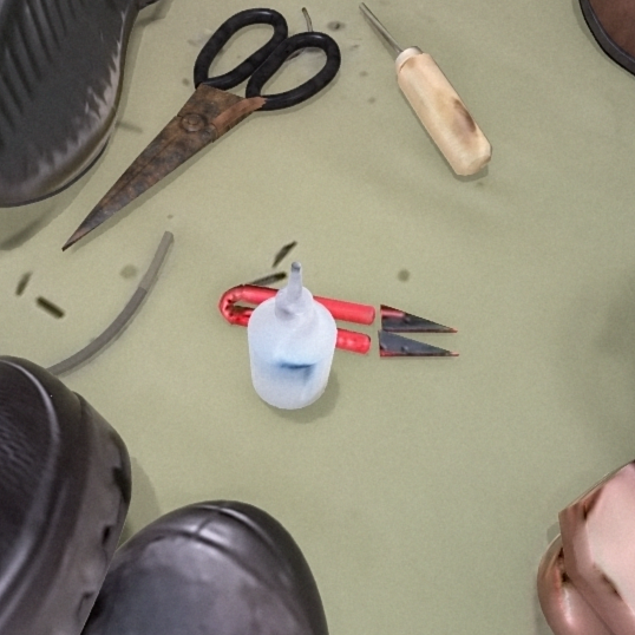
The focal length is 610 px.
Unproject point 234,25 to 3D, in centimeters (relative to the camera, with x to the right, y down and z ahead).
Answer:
(-5.2, -17.9, 38.6)

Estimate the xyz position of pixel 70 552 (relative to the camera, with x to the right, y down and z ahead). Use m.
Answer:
(-0.068, 0.064, 0.162)

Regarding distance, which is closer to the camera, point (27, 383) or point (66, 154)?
point (27, 383)

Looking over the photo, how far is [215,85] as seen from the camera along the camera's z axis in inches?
14.17

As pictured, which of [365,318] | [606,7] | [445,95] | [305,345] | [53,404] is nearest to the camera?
[53,404]

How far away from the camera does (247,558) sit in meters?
0.183

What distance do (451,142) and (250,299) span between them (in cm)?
14.6

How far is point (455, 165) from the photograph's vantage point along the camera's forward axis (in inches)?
13.65

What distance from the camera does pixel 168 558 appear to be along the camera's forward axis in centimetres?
18.2

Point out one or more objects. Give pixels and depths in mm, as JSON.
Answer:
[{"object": "large scissors", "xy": [187, 129], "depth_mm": 340}, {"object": "white glue bottle", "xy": [286, 366], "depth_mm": 233}, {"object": "wooden handled awl", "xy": [417, 69], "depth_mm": 365}, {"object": "red thread snips", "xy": [393, 348], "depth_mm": 292}]

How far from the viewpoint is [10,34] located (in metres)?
0.266

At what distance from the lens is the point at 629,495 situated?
8.83 inches

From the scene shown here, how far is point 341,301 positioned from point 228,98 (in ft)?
0.473

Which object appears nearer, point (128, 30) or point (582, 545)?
point (582, 545)

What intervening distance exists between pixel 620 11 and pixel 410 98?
0.486ft

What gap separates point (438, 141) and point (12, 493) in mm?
286

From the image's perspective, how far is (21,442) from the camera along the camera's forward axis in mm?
176

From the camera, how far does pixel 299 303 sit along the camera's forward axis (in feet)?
0.710
